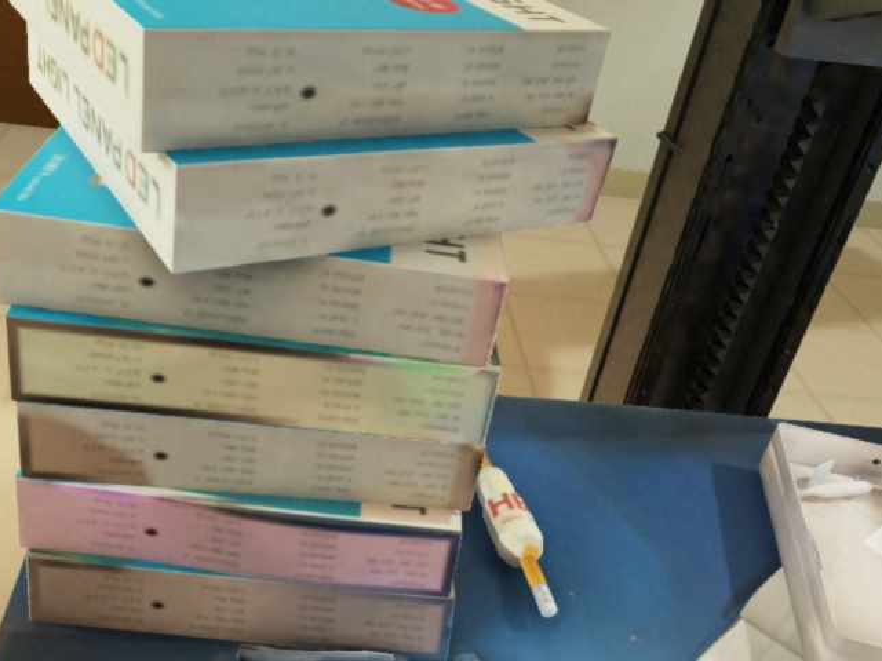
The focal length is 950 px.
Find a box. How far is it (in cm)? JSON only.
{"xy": [397, 547], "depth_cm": 38.0}
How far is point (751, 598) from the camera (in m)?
0.472
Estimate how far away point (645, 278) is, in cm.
74.4
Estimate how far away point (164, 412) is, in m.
0.350
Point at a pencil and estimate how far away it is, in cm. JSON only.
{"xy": [524, 546], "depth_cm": 45.7}
